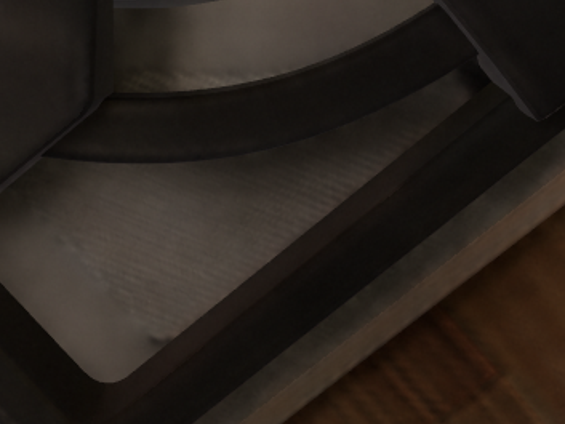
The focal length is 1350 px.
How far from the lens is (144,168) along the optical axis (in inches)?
5.61

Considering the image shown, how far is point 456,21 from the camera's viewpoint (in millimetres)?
119

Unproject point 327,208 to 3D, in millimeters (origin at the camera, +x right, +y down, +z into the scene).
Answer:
(5, 0, 142)

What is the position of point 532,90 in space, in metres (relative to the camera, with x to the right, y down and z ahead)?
(0.022, -0.011, 0.117)

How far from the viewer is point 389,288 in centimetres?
14.3

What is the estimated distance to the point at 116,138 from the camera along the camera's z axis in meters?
0.127

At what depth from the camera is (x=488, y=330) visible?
6.18 inches

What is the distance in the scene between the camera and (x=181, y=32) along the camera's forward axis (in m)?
0.138

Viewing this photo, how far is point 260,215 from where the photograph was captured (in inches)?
5.61

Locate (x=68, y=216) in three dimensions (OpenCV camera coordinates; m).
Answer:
(-0.022, 0.000, 0.145)

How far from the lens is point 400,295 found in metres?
0.144

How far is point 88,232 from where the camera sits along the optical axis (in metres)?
0.145

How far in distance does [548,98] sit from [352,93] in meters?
0.018
